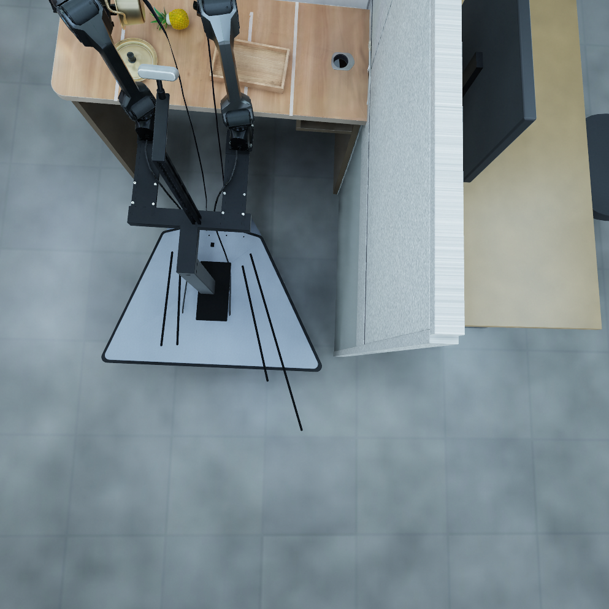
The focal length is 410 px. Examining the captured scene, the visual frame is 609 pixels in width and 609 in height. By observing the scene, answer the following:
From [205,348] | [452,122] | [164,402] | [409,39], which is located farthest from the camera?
[164,402]

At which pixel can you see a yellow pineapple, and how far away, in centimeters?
(175, 20), 143.3 centimeters

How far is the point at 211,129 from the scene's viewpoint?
2222 mm

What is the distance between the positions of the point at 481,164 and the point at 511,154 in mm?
395

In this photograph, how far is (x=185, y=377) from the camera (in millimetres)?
2030

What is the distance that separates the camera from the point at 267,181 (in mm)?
2197

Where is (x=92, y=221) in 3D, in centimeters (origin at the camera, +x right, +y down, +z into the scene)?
(-108.4, -42.2, 211.4)

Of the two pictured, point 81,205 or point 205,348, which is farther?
point 81,205

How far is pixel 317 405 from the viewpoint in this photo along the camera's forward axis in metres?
2.05

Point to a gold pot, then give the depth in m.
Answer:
[130,6], 1.224 m

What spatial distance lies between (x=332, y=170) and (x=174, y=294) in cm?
107.5

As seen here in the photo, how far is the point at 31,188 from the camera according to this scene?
212.1 centimetres

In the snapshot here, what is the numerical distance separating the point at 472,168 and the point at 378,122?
0.32 meters

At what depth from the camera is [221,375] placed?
6.696 ft

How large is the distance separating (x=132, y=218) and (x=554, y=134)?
60.77 inches

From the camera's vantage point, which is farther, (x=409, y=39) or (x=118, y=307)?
(x=118, y=307)

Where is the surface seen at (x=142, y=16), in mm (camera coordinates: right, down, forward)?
(-491, -874, 1261)

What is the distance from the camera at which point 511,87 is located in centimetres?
104.6

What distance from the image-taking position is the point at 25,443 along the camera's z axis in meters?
1.95
